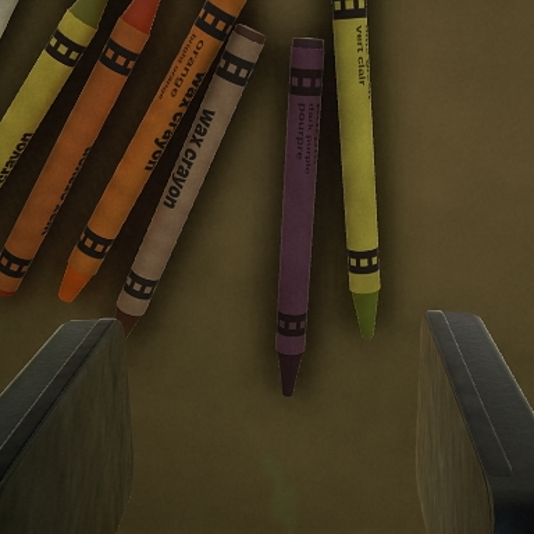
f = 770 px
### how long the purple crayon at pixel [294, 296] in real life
92 mm

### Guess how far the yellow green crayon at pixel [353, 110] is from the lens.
179 mm

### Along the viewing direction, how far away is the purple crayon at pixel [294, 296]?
195 mm

